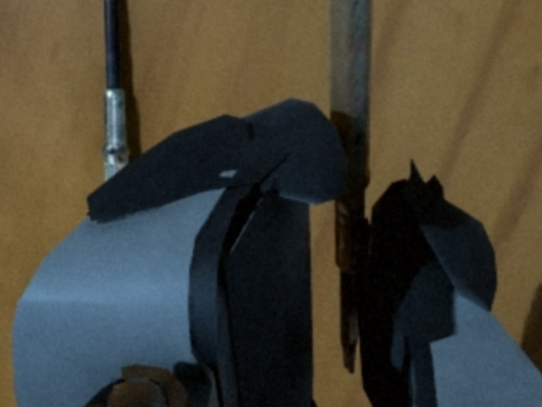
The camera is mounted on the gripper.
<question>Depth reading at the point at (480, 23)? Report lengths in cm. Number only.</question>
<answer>18.0</answer>
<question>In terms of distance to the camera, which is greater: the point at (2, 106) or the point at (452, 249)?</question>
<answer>point at (2, 106)</answer>
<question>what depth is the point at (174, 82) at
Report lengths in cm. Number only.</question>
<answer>19.4</answer>
